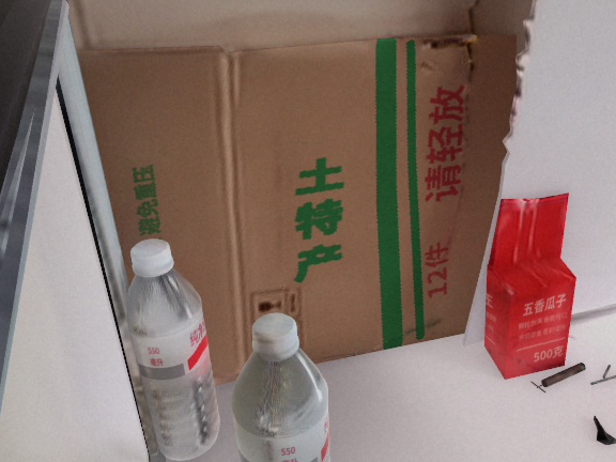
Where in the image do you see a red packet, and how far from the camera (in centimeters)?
[548,290], 62.1 centimeters

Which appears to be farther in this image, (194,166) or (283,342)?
(194,166)

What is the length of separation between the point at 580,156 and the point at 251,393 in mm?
416

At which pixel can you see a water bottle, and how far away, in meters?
(186,394), 0.552 meters

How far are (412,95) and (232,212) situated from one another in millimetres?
206

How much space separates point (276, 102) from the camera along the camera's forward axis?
0.554 meters

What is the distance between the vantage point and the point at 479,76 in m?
0.603

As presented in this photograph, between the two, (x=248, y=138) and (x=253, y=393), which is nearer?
(x=253, y=393)

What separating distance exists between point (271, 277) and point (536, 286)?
0.888 ft

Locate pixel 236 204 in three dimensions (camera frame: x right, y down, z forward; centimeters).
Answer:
(-6.7, -2.5, 58.9)

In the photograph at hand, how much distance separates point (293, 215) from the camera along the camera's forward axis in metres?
0.612

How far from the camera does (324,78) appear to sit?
0.557m

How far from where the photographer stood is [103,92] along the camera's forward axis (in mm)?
506

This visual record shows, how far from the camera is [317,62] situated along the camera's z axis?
1.798 ft

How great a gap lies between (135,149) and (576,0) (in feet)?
1.327

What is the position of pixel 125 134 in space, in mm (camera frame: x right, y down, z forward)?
(-154, -82, 526)

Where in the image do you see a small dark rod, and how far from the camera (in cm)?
(548, 383), 65.6 cm

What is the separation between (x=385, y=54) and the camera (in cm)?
56.3

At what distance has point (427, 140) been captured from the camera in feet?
2.029

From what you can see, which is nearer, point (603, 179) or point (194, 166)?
point (194, 166)
